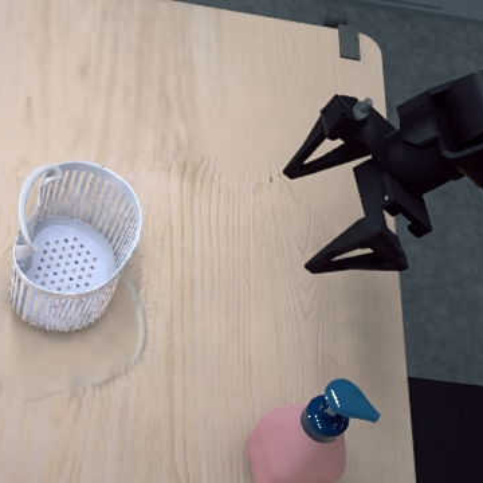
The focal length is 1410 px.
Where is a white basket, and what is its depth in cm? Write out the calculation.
Pixel: (27, 240)
Edges: (68, 331), (85, 161)
Apparent size = sqrt((85 - 68)**2 + (331 - 161)**2) = 171 px
Physical size ~ 15.5 cm
Depth = focal length * physical size / apparent size = 1410 * 15.5 / 171 = 127.8 cm
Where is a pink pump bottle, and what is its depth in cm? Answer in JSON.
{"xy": [310, 443], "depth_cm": 117.1}
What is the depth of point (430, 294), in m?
2.146
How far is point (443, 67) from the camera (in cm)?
238.1
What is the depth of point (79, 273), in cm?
132.6
